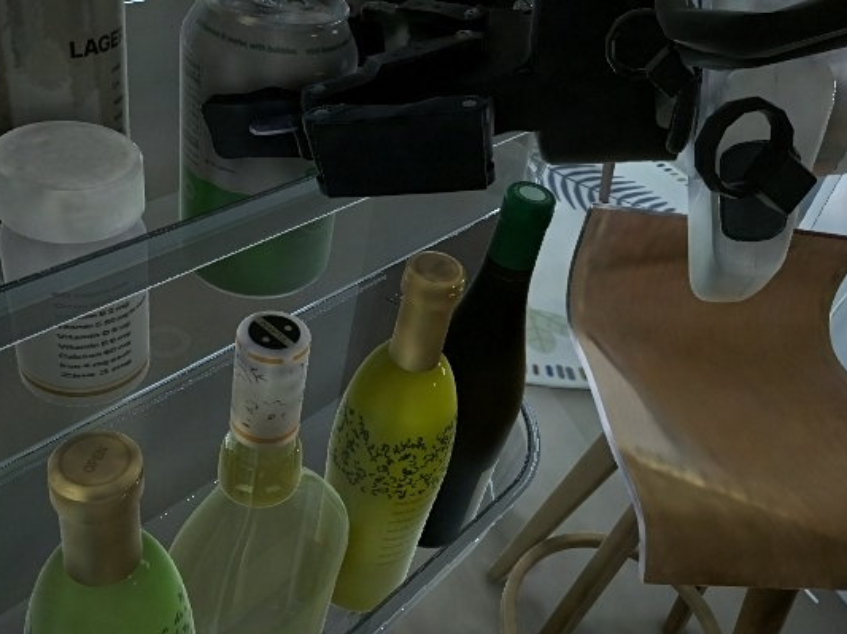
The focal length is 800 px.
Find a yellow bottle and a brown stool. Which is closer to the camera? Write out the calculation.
Yellow bottle: pixel (390, 426), depth ≈ 41.2 cm
Brown stool: pixel (803, 483), depth ≈ 77.8 cm
Comparison: 41.2 < 77.8
Answer: yellow bottle
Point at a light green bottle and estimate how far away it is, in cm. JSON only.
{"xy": [78, 599], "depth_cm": 27.9}
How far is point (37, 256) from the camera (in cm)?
24.2
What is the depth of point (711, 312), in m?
0.96
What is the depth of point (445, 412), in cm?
42.2
